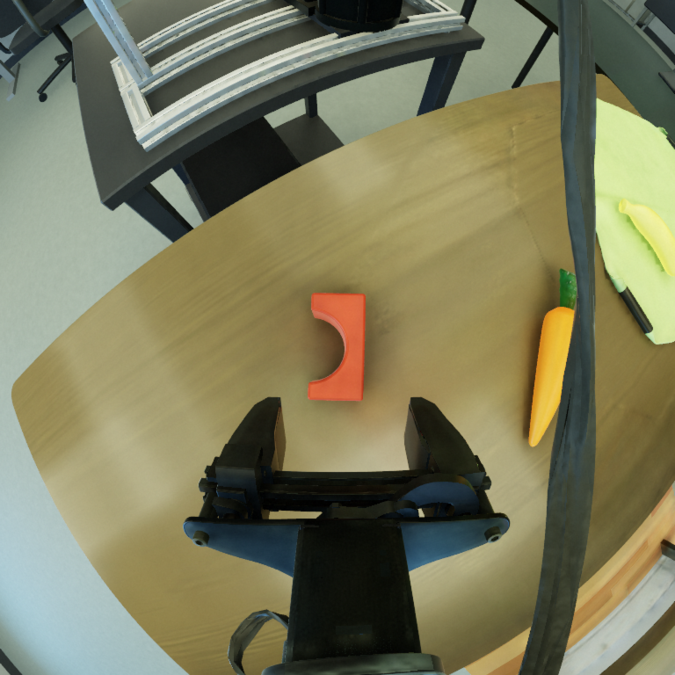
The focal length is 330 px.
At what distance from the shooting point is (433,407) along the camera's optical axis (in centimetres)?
13.0

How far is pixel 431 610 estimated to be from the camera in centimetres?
18.9

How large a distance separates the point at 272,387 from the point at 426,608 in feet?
0.683

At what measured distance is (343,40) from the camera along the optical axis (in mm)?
228

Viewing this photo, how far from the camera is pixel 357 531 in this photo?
0.077 metres

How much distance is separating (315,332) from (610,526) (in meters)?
0.315

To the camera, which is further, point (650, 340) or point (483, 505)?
point (650, 340)

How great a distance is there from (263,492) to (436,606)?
0.208 metres

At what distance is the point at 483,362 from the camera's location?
8.18 inches

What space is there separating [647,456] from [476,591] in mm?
201

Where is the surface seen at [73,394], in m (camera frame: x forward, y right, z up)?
(0.202, -0.209, -0.045)

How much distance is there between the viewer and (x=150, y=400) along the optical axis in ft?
0.666

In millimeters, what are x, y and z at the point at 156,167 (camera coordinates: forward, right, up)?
(243, -164, 154)

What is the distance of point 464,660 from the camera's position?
0.594 feet

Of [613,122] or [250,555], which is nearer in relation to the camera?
[250,555]

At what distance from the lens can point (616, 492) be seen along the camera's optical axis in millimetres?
198
